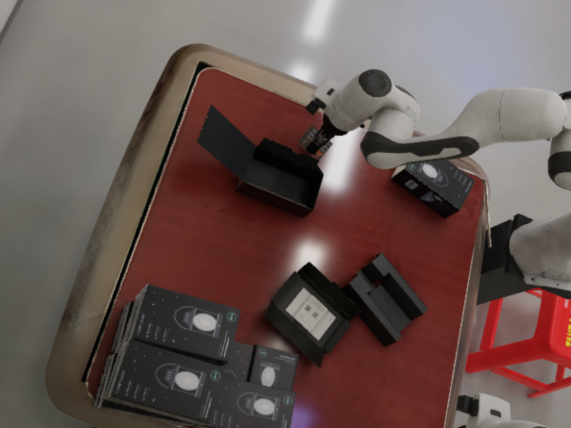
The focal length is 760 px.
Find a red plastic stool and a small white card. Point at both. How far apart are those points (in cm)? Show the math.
Red plastic stool: pixel (562, 329), depth ≈ 241.6 cm
Small white card: pixel (310, 318), depth ≈ 176.7 cm
Offset in the image plane ≈ 81.9 cm
Depth offset = 241.6 − 176.7 = 64.9 cm
Distance = √(offset in the image plane² + depth offset²) = √(81.9² + 64.9²) = 104.5 cm
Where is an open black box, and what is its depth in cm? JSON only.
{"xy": [290, 187], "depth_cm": 186.6}
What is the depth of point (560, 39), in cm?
343.0
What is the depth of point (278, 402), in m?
1.537
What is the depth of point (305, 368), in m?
1.734
